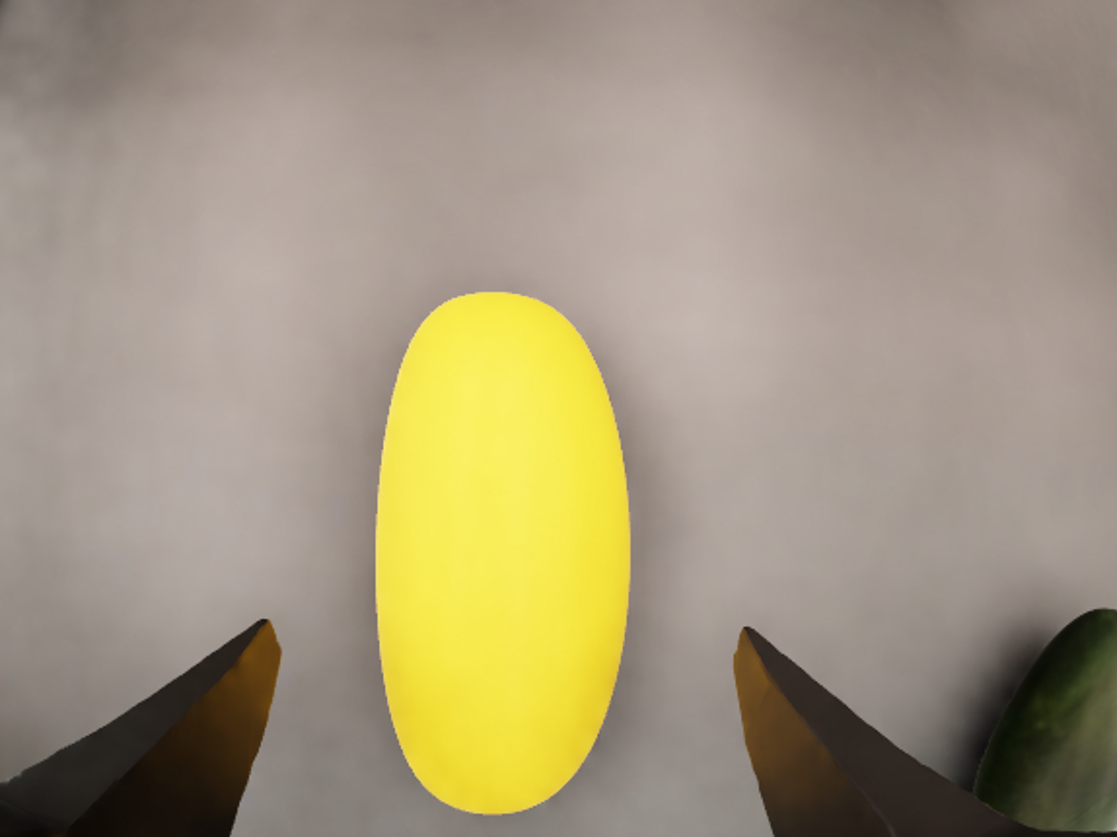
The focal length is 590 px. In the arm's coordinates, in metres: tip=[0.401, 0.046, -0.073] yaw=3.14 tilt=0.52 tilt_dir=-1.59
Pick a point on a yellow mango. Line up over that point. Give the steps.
Yellow mango: pixel (520, 472)
Going straight down, the gripper lands at: (502, 653)
Gap right in the image ~ 0.003 m
Gap up in the image ~ 0.034 m
Image right, in the arm's axes = (cos(yaw), sin(yaw)) = (cos(3.14), sin(3.14)) = (-1.000, 0.002)
Image up, in the arm's axes = (-sin(yaw), cos(yaw)) = (-0.002, -1.000)
Move = gap right * image right + gap up * image up = 0.003 * (-1.000, 0.002) + 0.034 * (-0.002, -1.000) = (-0.003, -0.034) m
New position = tip + move = (0.401, 0.046) + (-0.003, -0.034) = (0.398, 0.012) m
Distance to move = sqrt((-0.003)**2 + (-0.034)**2) = 0.034 m
Lined up before the move (within 0.02 m)? 0.034 >= 0.02, so no
